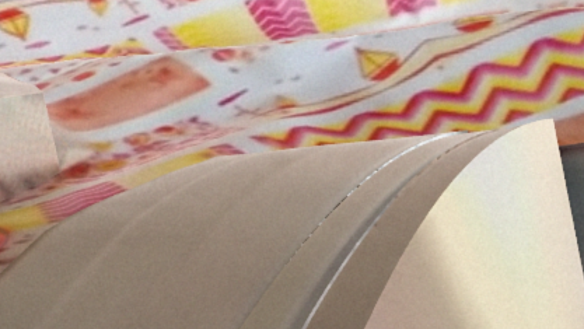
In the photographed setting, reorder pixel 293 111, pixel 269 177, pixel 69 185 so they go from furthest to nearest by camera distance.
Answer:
1. pixel 293 111
2. pixel 69 185
3. pixel 269 177

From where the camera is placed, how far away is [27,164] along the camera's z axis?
0.461 m

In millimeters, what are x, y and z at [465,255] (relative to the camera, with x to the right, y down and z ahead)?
(33, 17, 216)

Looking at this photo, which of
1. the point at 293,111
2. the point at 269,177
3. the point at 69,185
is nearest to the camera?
the point at 269,177

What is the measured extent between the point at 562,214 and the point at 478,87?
0.737ft

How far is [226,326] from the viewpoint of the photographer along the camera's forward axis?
0.184m

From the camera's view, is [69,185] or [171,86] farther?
[171,86]

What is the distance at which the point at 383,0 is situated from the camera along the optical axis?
66.7cm

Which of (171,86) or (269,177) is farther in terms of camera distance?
(171,86)

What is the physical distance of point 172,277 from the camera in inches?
8.26

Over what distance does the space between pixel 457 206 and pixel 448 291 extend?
0.021m

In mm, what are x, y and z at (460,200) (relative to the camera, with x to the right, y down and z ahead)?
(32, 7, 220)

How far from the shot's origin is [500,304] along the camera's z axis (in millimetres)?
228

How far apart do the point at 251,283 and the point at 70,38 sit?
0.480 m

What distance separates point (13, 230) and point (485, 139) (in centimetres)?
19.9

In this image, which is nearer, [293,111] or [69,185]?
[69,185]

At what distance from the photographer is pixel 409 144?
10.75 inches

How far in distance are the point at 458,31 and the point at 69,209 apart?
20.8 centimetres

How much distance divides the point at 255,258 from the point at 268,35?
462 mm

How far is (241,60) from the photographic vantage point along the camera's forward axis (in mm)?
544

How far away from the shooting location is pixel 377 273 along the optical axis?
0.608 ft

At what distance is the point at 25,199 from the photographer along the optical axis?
1.491ft

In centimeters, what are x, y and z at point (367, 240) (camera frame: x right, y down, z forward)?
(1.3, 1.3, 20.2)
